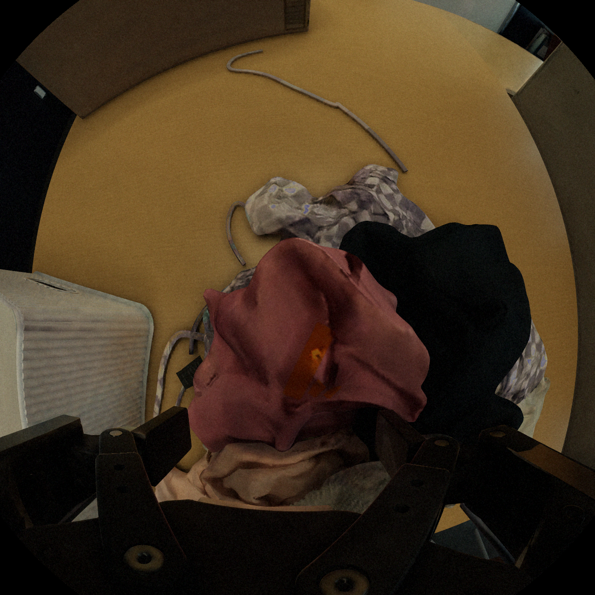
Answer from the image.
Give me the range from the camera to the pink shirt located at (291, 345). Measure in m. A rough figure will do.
0.14
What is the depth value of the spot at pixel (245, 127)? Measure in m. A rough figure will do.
0.26
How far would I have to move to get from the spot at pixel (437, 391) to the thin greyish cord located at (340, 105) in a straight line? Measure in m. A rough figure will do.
0.34
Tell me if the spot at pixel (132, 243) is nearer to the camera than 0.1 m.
No
